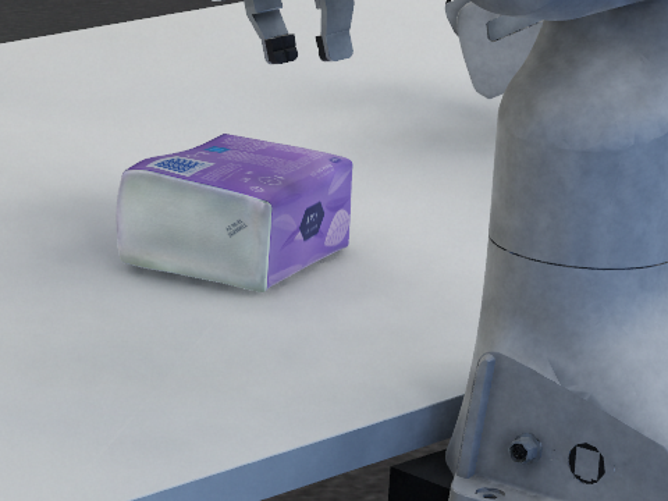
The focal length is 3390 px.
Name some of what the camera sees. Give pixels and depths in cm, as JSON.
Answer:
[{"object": "purple tissue pack", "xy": [216, 235], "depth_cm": 212.8}]

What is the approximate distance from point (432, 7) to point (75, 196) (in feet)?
2.361

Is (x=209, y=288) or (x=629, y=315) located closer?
(x=629, y=315)

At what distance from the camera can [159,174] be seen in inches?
84.02

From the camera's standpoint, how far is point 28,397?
191.3cm

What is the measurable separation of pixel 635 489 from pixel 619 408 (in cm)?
4.5

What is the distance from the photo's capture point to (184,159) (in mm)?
2171

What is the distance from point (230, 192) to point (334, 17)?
0.135m

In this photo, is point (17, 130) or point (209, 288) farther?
point (17, 130)

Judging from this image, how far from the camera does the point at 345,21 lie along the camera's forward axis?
7.093 feet

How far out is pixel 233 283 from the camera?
213.1 cm

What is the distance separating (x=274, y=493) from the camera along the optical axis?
1.856 meters

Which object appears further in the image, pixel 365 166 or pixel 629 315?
pixel 365 166

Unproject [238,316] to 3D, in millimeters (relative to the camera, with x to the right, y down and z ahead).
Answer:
(-58, 41, 2079)

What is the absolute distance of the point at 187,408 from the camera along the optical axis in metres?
1.911

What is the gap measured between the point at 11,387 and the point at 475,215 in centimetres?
50.2

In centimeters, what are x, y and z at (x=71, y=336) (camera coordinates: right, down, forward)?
(-15.7, 5.1, 202.3)

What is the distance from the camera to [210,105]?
258.2 cm
